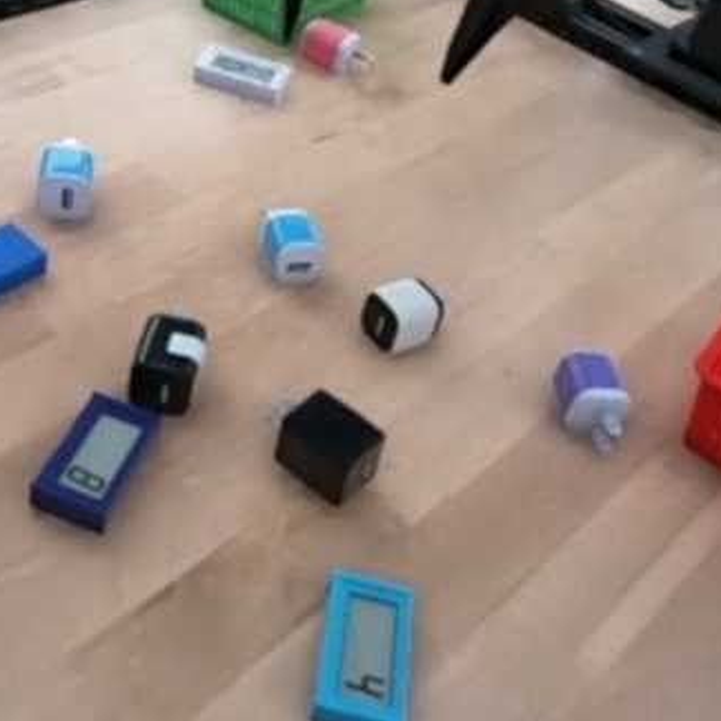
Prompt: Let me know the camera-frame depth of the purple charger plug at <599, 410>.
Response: 519 mm

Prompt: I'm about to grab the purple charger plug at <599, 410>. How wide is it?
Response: 32 mm

